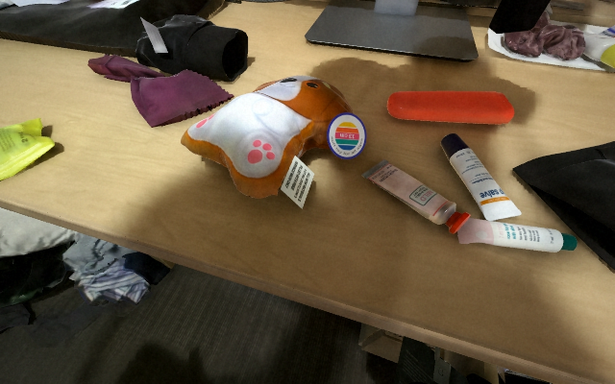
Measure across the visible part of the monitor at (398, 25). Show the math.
Actual size ≈ 24.6 cm
Edge pixels: (319, 16), (472, 35)
Apparent size = sqrt((472 - 319)^2 + (35 - 16)^2) = 154 px
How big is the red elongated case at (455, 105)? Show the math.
Actual size ≈ 12.1 cm
Edge pixels: (387, 103), (513, 108)
Apparent size = sqrt((513 - 387)^2 + (108 - 103)^2) = 126 px
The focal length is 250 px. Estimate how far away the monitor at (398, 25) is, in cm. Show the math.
Distance = focal length * actual size / apparent size = 250 * 24.6 / 154 = 39.9 cm
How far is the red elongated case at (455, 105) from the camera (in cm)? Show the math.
Distance = focal length * actual size / apparent size = 250 * 12.1 / 126 = 24.0 cm
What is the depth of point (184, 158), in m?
0.227
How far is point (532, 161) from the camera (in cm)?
21.2
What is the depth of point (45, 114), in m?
0.269
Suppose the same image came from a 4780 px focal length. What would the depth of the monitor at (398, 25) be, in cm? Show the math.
Distance = focal length * actual size / apparent size = 4780 * 24.6 / 154 = 763.6 cm
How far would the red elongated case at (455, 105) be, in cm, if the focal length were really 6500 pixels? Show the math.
Distance = focal length * actual size / apparent size = 6500 * 12.1 / 126 = 624.2 cm
